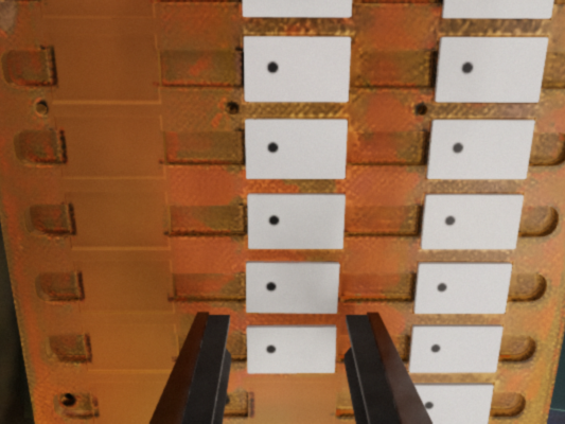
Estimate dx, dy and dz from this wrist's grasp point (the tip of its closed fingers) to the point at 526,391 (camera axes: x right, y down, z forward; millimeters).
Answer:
(98, 28, 24)

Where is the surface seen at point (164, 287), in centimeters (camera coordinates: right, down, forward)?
(-4.5, 2.9, 20.6)

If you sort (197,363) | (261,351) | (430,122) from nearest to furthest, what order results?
(197,363)
(430,122)
(261,351)

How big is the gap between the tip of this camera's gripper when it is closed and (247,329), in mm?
20

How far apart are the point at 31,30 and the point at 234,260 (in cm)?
10.3

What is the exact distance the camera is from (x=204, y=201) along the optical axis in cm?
19.4

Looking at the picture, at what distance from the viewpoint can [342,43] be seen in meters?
0.176

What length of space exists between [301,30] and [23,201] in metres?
0.115

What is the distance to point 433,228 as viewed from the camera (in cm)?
19.7

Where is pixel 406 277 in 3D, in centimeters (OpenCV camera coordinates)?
(4.8, 2.5, 21.0)

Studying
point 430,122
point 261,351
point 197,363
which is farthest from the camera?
point 261,351

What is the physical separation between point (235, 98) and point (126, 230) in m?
0.063

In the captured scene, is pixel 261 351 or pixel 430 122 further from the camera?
pixel 261 351

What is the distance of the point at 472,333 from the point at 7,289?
2.721 ft

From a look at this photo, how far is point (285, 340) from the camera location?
0.211 m

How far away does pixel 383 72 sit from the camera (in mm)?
185

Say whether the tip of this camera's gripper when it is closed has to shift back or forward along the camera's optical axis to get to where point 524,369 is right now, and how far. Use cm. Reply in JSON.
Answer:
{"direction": "forward", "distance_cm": 2.1}

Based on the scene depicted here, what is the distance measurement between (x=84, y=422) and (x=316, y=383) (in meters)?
0.098

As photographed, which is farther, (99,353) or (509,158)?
(99,353)

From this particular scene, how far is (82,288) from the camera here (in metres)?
0.206

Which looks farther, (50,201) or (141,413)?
(141,413)

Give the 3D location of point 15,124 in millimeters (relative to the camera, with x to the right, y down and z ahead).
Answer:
(-91, -30, 185)

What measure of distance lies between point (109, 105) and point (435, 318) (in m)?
0.144

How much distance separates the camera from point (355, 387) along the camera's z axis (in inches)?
6.97

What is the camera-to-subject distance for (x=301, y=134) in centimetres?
18.5

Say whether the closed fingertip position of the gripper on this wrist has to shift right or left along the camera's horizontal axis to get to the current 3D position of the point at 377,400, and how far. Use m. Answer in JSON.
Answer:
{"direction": "right", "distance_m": 0.024}

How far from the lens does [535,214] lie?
0.202 meters
